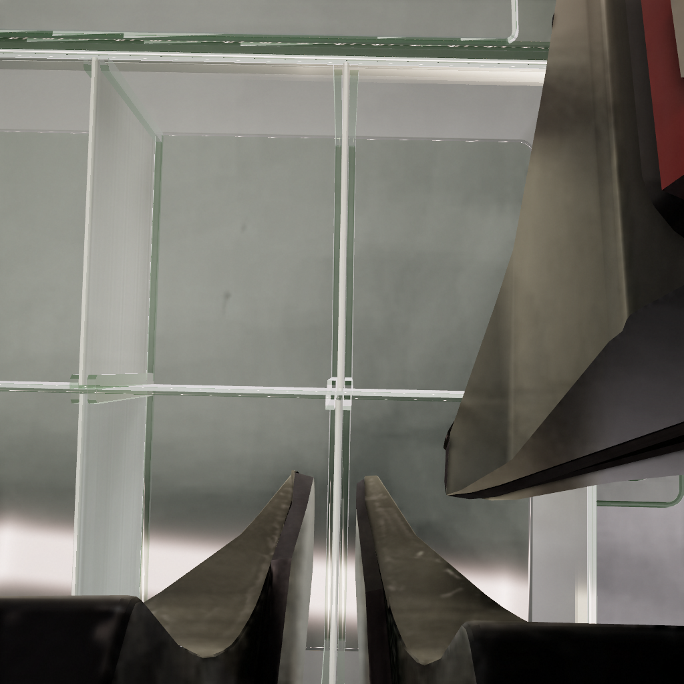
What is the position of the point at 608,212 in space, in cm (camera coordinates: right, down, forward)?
(2.7, -1.3, 6.9)

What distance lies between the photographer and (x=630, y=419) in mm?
81

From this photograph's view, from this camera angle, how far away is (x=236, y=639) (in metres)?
0.07

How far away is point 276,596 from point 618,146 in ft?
0.22

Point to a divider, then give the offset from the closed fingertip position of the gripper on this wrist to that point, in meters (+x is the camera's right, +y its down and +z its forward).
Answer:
[336, 558], offset (0.001, 0.012, -0.018)

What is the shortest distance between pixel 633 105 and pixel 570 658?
0.176 ft

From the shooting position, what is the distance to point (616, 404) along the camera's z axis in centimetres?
7.7

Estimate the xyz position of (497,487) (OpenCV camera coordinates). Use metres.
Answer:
(0.026, 0.024, 0.113)

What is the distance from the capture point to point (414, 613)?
0.08 metres

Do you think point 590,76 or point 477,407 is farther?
point 477,407

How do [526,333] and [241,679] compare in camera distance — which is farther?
[526,333]

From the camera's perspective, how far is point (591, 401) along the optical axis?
77 millimetres

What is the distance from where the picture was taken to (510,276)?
114 mm

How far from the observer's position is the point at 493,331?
0.12 metres

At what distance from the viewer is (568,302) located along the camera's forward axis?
0.258ft

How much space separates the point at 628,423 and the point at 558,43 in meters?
0.05

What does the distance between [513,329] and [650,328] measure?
4.7 cm

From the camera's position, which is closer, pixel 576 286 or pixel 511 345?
pixel 576 286
